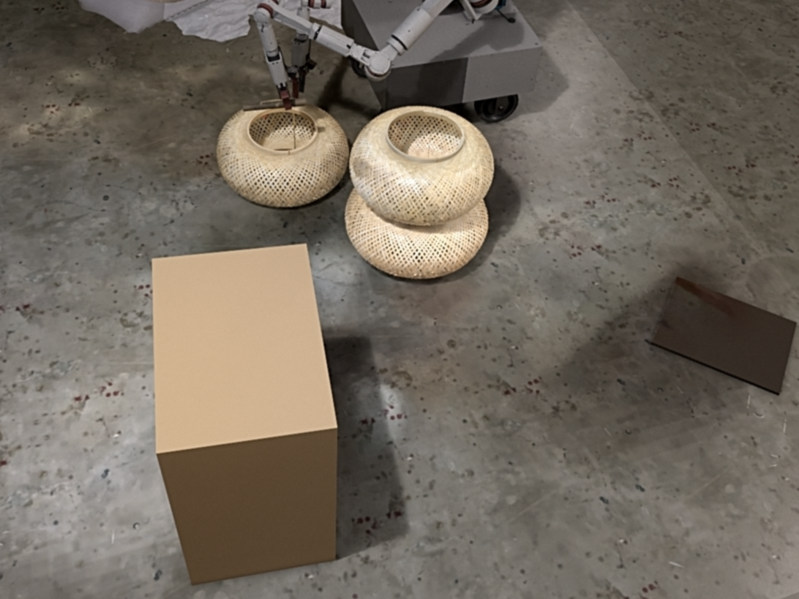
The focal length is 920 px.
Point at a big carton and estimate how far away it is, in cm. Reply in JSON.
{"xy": [276, 407], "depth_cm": 183.3}
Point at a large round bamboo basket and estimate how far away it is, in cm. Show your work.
Position in the image: (241, 145)
Edges: (218, 163), (348, 149)
Apparent size = √((348 − 218)² + (163 − 149)²) = 131 px
Real size ≈ 45.7 cm
Depth = focal length × real size / apparent size = 920 × 45.7 / 131 = 320.9 cm
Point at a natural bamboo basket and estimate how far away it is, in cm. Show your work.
Position in the image: (390, 162)
Edges: (349, 165), (493, 165)
Apparent size = 493 − 349 = 144 px
Real size ≈ 43.0 cm
Depth = focal length × real size / apparent size = 920 × 43.0 / 144 = 274.7 cm
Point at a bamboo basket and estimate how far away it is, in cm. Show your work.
Position in the image: (378, 224)
Edges: (346, 229), (482, 242)
Apparent size = √((482 − 346)² + (242 − 229)²) = 137 px
Real size ≈ 42.8 cm
Depth = focal length × real size / apparent size = 920 × 42.8 / 137 = 287.4 cm
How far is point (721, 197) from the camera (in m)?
3.317
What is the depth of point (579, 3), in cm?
409.1
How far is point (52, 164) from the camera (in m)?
3.094
